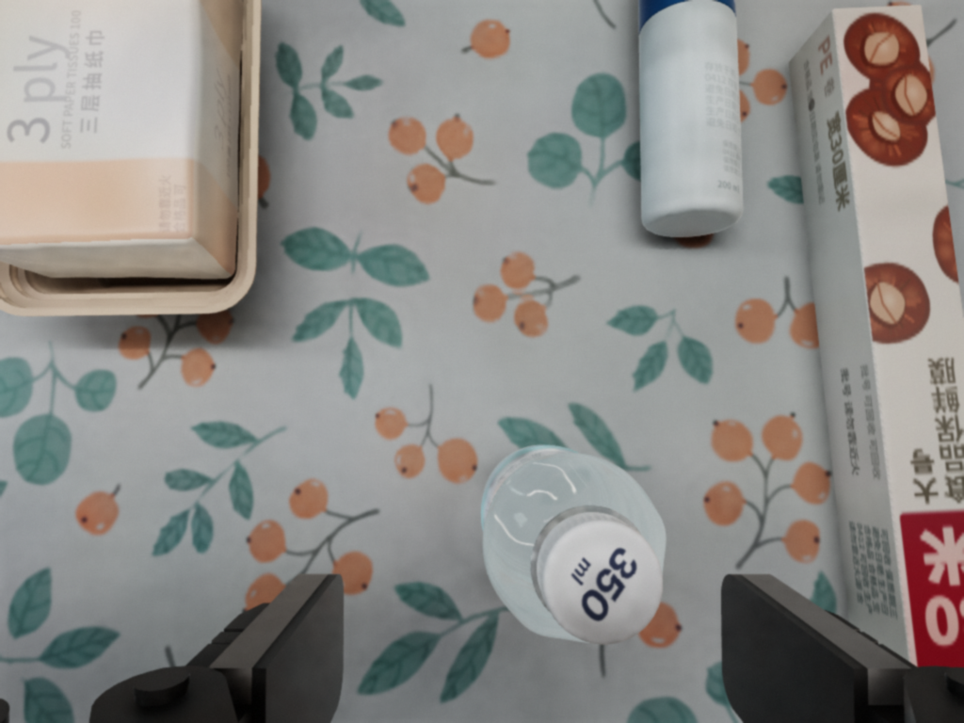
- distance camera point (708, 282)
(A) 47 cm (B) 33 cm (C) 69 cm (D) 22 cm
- B
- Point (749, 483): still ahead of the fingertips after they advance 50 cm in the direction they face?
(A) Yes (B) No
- B
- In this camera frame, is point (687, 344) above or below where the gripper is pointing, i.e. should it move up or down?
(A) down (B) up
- B
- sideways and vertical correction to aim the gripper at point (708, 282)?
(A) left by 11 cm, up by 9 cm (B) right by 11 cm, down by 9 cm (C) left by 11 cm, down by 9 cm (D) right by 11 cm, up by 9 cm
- D
